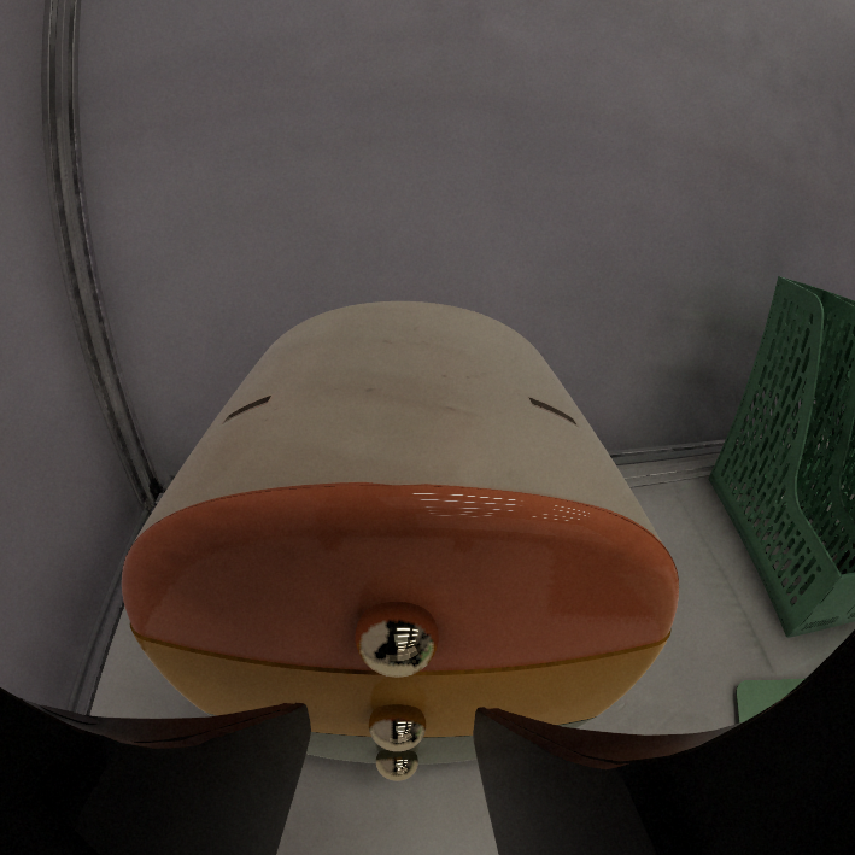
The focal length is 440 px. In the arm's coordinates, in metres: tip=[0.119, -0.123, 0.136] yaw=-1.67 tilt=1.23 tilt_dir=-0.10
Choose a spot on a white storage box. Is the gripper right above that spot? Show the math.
White storage box: at (397, 501)
Where the gripper would land: (398, 810)
Gap right in the image ≈ 0.002 m
Gap up in the image ≈ 0.035 m
Image right, in the arm's axes = (cos(yaw), sin(yaw)) = (cos(-1.67), sin(-1.67)) = (-0.099, -0.995)
Image up, in the arm's axes = (-sin(yaw), cos(yaw)) = (0.995, -0.099)
Move = gap right * image right + gap up * image up = 0.002 * (-0.099, -0.995) + 0.035 * (0.995, -0.099) = (0.035, -0.005) m
Target = tip + move = (0.119, -0.123) + (0.035, -0.005) = (0.154, -0.128) m
Length of the move = sqrt(0.035^2 + (-0.005)^2) = 0.035 m
Lined up (within 0.02 m)? 0.035 >= 0.02, so no
